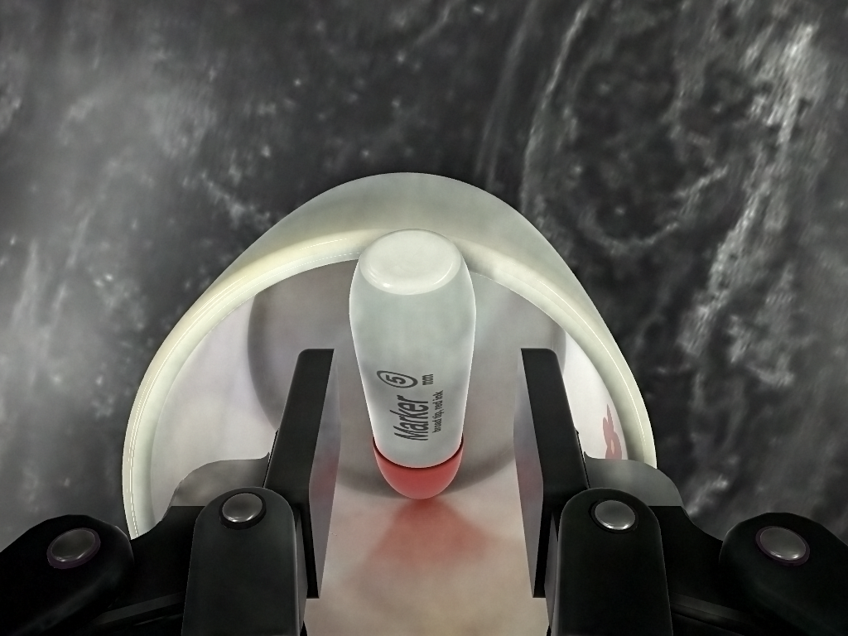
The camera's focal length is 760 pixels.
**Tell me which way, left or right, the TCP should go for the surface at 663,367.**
right

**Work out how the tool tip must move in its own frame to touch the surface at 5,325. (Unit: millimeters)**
left: 125 millimeters, down: 34 millimeters, forward: 83 millimeters

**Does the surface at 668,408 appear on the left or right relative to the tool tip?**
right

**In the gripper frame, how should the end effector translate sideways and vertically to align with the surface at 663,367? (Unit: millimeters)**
right: 71 millimeters, down: 45 millimeters

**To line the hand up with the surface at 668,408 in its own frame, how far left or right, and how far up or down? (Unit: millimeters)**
right: 74 millimeters, down: 58 millimeters

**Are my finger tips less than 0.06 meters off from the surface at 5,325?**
no

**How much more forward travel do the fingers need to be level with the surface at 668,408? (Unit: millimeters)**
75 millimeters

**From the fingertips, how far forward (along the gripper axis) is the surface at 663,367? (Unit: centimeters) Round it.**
8 centimeters

